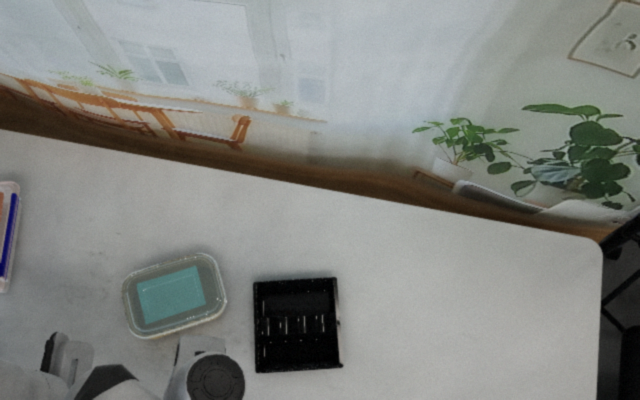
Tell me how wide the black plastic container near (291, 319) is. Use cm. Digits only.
14.5

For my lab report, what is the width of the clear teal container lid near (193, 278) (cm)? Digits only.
16.9

